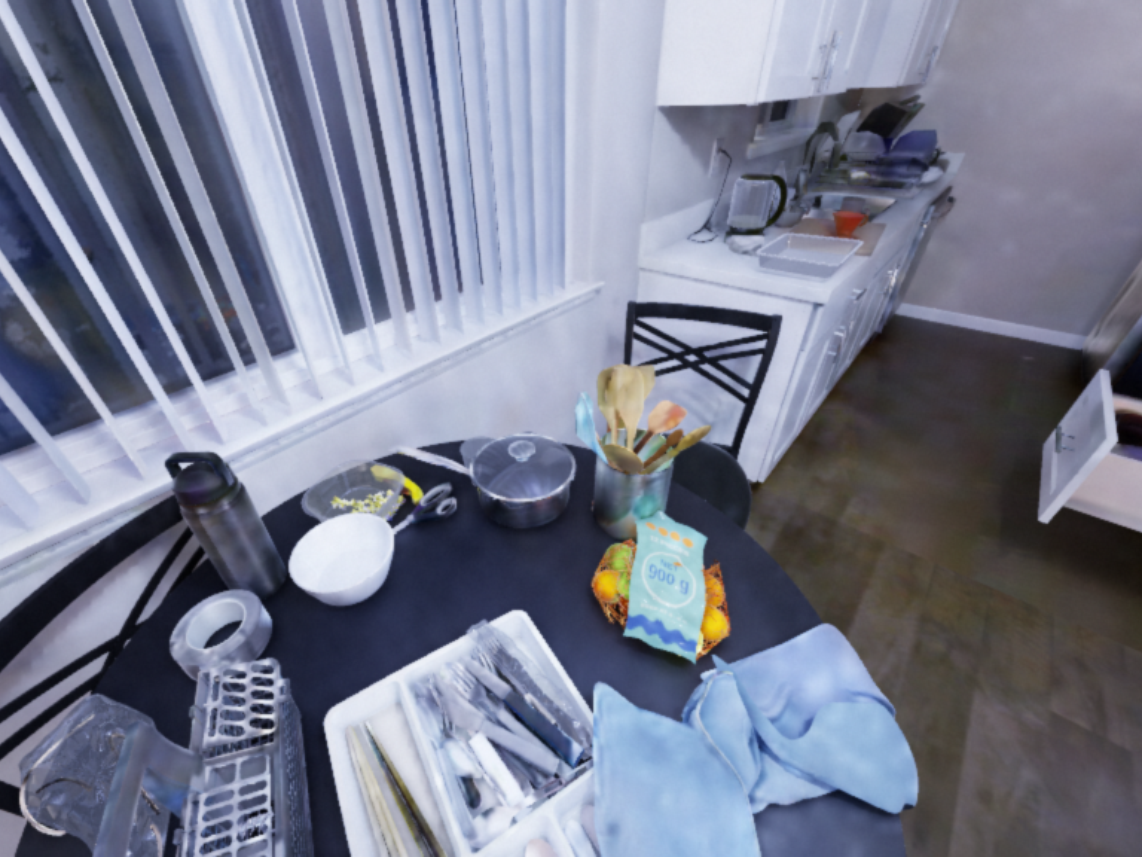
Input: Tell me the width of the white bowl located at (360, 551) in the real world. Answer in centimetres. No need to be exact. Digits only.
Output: 16
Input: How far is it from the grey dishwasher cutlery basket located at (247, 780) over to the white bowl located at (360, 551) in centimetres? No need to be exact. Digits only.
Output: 40
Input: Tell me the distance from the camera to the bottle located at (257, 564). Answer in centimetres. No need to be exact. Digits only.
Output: 75
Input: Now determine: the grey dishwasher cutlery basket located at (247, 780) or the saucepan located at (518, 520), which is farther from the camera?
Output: saucepan
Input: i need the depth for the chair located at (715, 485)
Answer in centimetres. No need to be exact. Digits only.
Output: 135
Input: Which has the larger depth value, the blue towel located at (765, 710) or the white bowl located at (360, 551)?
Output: white bowl
